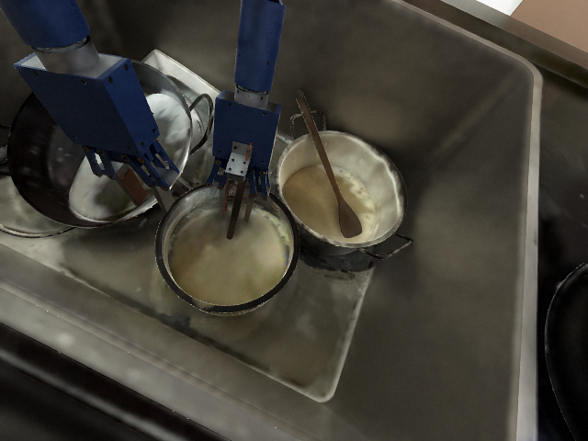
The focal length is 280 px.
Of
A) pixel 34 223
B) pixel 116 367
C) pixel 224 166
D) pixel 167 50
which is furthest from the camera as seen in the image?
pixel 167 50

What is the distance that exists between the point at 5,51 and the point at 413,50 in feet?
2.22

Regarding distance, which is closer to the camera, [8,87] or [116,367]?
[116,367]

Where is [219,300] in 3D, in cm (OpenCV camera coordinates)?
(-11.7, 12.6, 43.2)

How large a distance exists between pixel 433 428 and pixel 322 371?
27.3 cm

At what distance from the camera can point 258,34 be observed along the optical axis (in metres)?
0.29

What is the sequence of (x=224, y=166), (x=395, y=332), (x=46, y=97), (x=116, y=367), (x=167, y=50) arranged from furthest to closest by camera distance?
(x=167, y=50)
(x=224, y=166)
(x=395, y=332)
(x=46, y=97)
(x=116, y=367)

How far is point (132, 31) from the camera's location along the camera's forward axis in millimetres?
609

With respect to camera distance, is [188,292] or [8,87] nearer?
[188,292]

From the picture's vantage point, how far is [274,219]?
1.669ft

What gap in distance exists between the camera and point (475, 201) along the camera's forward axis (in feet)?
1.13

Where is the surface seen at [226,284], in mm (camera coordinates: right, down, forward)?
(-109, 103, 445)

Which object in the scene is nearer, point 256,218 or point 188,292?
point 188,292

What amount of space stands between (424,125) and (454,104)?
0.06 meters

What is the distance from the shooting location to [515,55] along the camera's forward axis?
383 mm

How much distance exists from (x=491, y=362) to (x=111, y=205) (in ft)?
1.82

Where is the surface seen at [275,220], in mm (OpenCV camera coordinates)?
(-35, -1, 508)

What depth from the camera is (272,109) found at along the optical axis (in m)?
0.36

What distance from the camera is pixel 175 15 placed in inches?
20.96

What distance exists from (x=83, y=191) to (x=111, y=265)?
0.15 metres

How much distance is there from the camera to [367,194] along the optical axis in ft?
2.11

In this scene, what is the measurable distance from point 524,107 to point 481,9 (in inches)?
6.32

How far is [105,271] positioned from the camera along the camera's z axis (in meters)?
0.49
